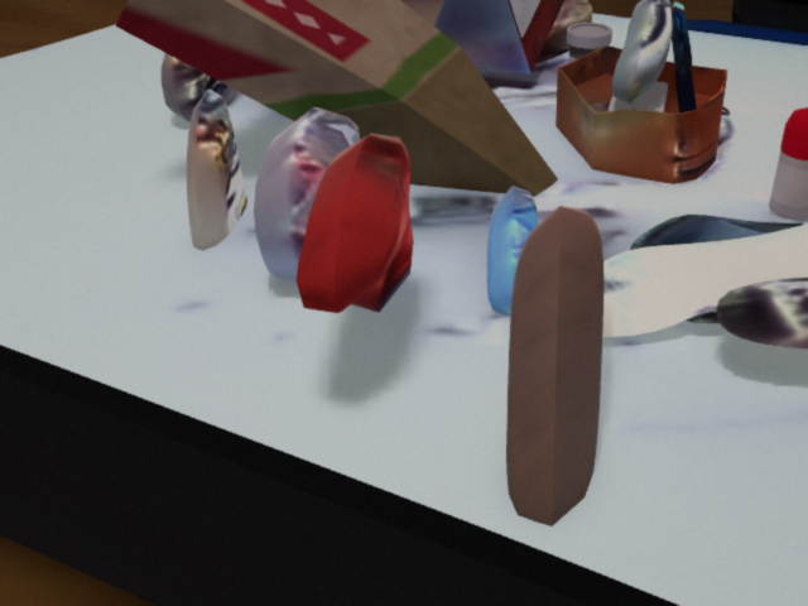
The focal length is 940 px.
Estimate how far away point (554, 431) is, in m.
0.472
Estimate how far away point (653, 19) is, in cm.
80.4
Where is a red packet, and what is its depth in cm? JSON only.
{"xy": [362, 190], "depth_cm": 53.4}
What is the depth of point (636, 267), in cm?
64.4
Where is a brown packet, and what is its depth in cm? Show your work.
Position in the image: (559, 356)
Endpoints: (548, 525), (561, 205)
Span in pixels = √((561 - 548)² + (525 - 205)²) = 320 px
Real span ≈ 17.8 cm
Depth = focal length × real span / span in pixels = 940 × 17.8 / 320 = 52.3 cm
